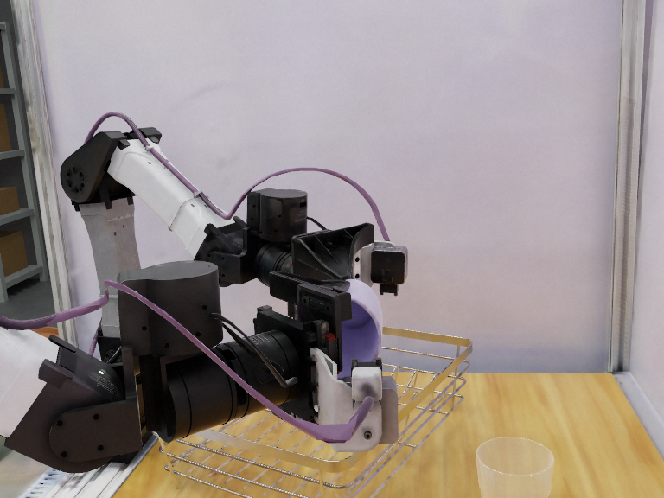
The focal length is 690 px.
[request] How far from the point at (398,303) is the point at (87,290)?
(A) 3.3 ft (B) 1.2 ft (C) 2.0 ft
[reply] C
[request] Measure how far the point at (60,348) and the point at (229,41) are from each other.
(A) 4.2 ft (B) 2.8 ft
[reply] B
[request] What depth does the camera see the point at (333,117) at?
(A) 4.0 ft (B) 10.5 ft (C) 6.5 ft (D) 17.1 ft
[reply] A
